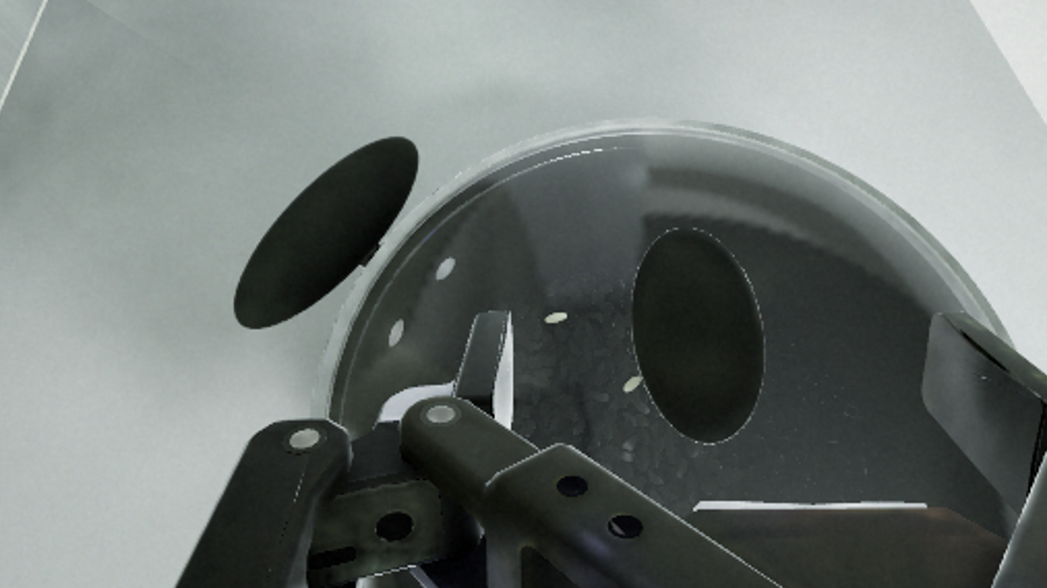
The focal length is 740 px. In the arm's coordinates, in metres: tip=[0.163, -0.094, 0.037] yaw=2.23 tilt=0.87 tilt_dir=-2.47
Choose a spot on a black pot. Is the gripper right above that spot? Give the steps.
Black pot: at (336, 243)
Spot straight below the gripper: (692, 367)
Offset right in the picture ≈ -0.119 m
Offset up in the picture ≈ 0.072 m
Picture right, in the arm's axes = (cos(yaw), sin(yaw)) = (cos(2.23), sin(2.23)) = (-0.612, 0.790)
Picture up, in the arm's axes = (-sin(yaw), cos(yaw)) = (-0.790, -0.612)
Move = offset right × picture right + offset up × picture up = -0.119 × (-0.612, 0.790) + 0.072 × (-0.790, -0.612) = (0.016, -0.138) m
Goal = tip + move = (0.163, -0.094) + (0.016, -0.138) = (0.179, -0.232) m
Length of the move = √(0.016² + (-0.138)²) = 0.139 m
Lined up (within 0.02 m)? 0.139 ≥ 0.02, so no
